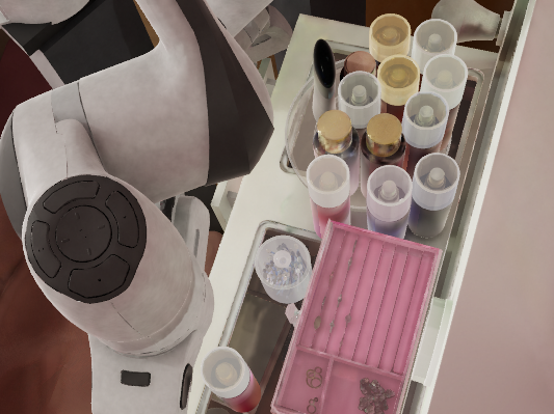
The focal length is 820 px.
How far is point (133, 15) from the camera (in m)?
1.120
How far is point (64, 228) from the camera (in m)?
0.455
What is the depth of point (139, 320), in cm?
48.5
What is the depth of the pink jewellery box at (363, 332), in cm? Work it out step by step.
Real size ≈ 15.4 cm
Edge pixels: (285, 312), (416, 346)
Size in the image = √((416 − 285)² + (346 − 312)²) = 135 px
Depth = focal length × real size / size in the image = 820 × 15.4 / 135 = 93.5 cm
